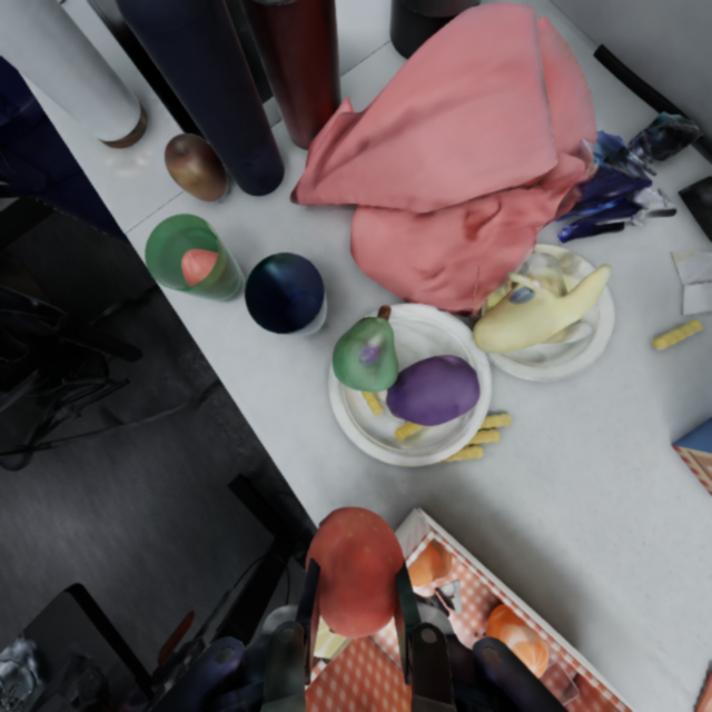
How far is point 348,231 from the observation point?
13.09 inches

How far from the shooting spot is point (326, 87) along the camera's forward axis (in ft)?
0.913

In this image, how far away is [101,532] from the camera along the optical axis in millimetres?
1197

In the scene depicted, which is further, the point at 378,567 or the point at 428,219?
the point at 428,219

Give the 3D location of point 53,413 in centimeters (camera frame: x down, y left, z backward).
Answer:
(16.4, 86.7, -75.0)

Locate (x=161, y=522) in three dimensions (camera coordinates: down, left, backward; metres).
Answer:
(0.755, 0.881, -1.185)

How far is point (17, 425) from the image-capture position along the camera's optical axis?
792 millimetres

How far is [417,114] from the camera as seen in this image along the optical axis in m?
0.232

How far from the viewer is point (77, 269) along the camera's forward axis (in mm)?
1333

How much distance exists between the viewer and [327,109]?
30.0 cm

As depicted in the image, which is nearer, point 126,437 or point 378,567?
point 378,567

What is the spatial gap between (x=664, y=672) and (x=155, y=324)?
1.714 meters

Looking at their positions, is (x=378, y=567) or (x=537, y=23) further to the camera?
(x=537, y=23)

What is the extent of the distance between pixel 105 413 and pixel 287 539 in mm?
1059

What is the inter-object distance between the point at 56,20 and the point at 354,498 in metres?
0.577

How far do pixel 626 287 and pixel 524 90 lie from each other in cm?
24.1

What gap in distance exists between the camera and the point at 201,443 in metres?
1.208
